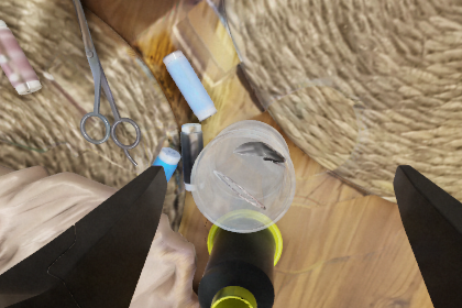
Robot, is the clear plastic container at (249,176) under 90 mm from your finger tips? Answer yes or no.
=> no
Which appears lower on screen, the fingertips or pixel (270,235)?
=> In the image, pixel (270,235) appears lower than the fingertips.
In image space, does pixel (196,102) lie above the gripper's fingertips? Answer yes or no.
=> Yes.
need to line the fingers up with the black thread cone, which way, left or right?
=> Left!
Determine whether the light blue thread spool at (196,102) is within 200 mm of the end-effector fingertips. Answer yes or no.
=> yes
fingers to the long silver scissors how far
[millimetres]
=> 193 mm, roughly.
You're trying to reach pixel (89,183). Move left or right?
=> From what I can see, left.
